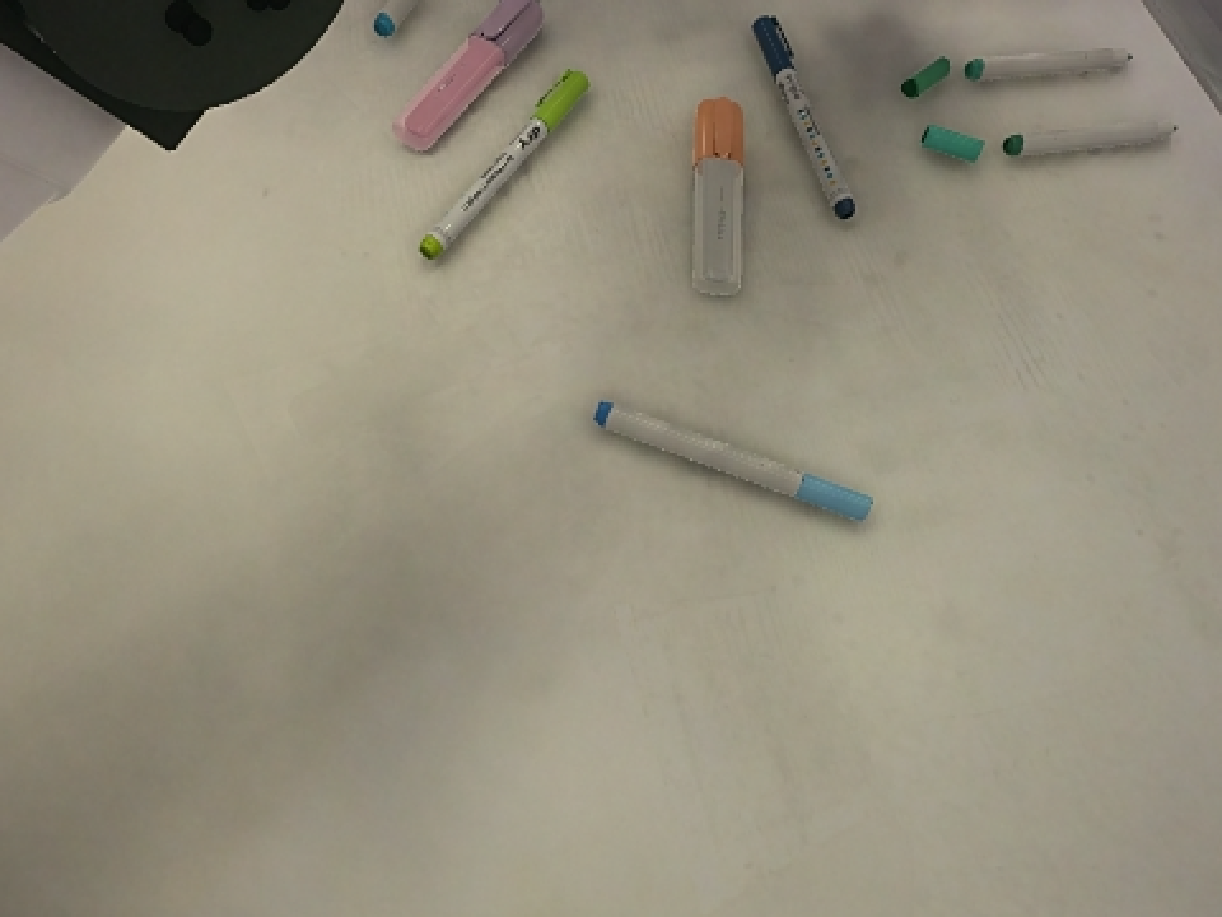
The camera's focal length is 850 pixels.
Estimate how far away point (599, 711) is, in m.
0.326
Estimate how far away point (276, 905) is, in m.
0.288
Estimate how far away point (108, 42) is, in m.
0.133
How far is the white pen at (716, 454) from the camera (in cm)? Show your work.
Real size ≈ 9.3 cm
Edges: (596, 411), (798, 484)
Size in the image = √((798 - 596)² + (484 - 411)²) = 215 px
Distance = focal length · real size / size in the image = 850 · 9.3 / 215 = 36.8 cm
